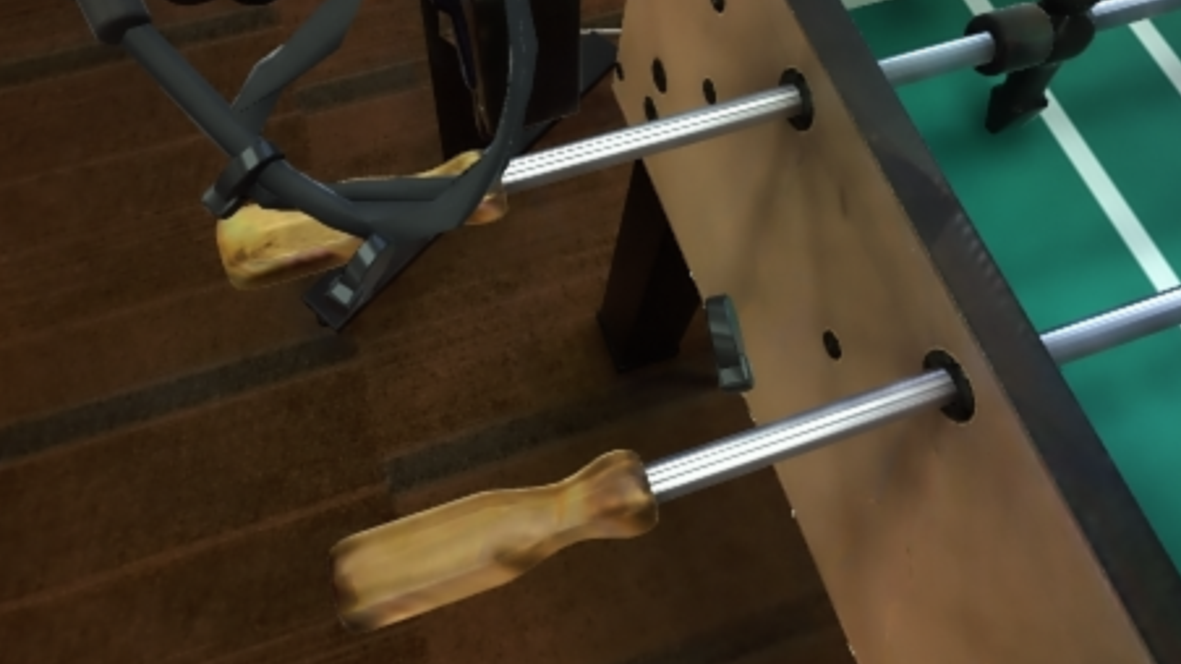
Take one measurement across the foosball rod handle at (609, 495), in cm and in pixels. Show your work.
Actual span ≈ 25.6 cm
Endpoints: (332, 593), (950, 376)
Span in the image = √((950 - 332)² + (593 - 376)²) = 655 px
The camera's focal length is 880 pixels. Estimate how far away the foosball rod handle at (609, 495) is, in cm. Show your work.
Depth = focal length × actual span / span in the image = 880 × 25.6 / 655 = 34.4 cm
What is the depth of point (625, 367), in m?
1.17
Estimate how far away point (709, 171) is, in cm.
57.4
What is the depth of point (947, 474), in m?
0.39
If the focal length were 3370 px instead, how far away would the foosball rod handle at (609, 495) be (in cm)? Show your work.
Depth = focal length × actual span / span in the image = 3370 × 25.6 / 655 = 131.7 cm
